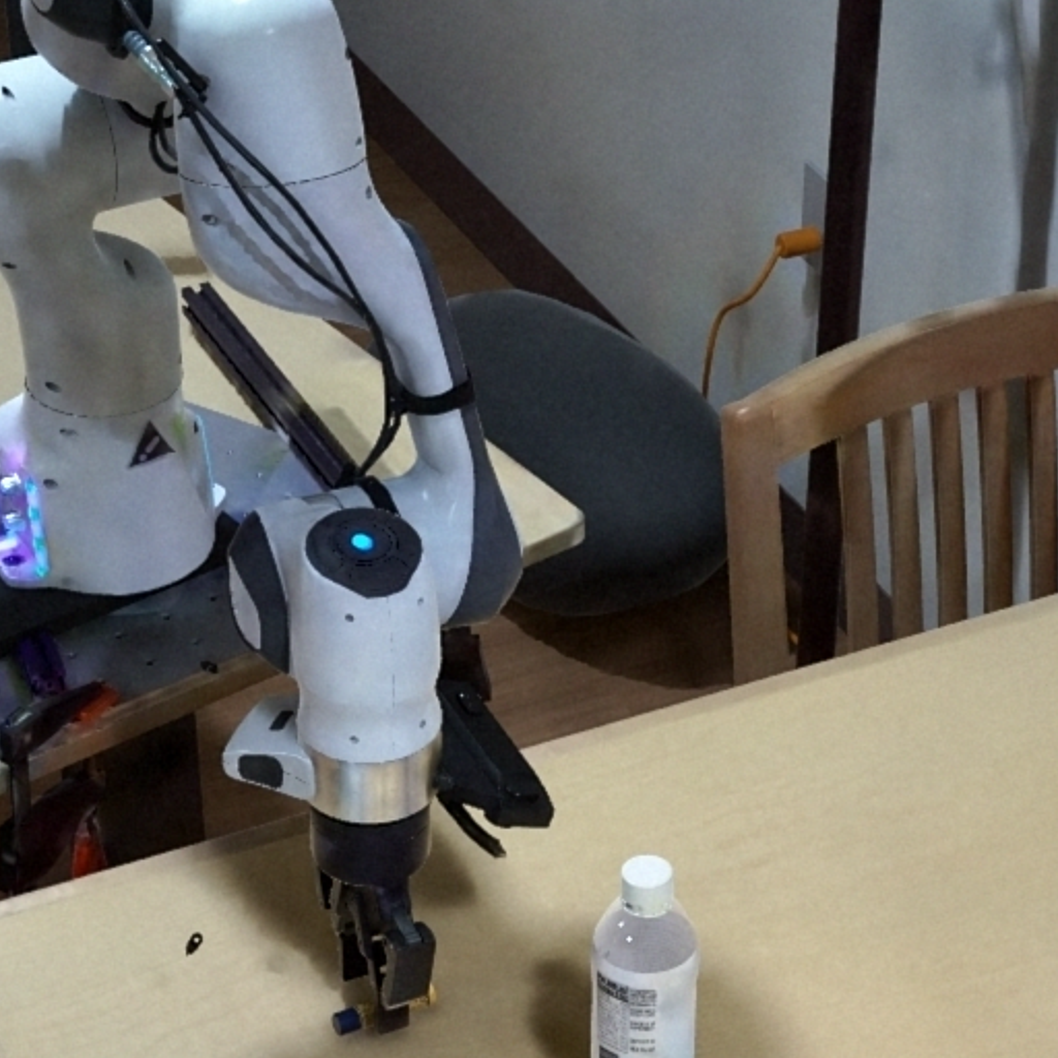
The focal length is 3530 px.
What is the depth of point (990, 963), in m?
2.343
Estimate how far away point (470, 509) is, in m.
2.162
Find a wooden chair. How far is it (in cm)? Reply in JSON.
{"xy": [924, 356], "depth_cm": 278.9}
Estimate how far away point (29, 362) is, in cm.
245.7
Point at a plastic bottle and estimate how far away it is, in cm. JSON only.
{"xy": [639, 1050], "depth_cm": 212.9}
